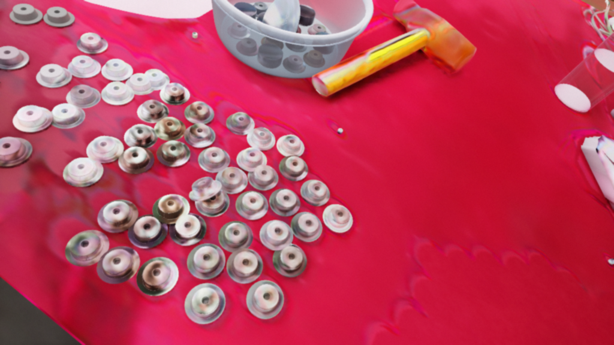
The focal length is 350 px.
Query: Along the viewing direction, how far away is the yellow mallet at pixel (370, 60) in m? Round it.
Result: ~0.51 meters
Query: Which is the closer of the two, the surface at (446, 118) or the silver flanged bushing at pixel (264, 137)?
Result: the silver flanged bushing at pixel (264, 137)
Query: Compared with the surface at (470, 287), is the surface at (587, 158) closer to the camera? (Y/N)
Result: N
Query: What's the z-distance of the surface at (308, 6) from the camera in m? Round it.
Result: ~0.56 meters
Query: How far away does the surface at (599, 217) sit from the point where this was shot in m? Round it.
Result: ~0.48 meters
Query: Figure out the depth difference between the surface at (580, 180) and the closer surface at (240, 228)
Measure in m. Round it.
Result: ~0.18 meters
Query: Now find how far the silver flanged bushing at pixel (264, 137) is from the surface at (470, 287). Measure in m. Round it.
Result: ~0.28 meters
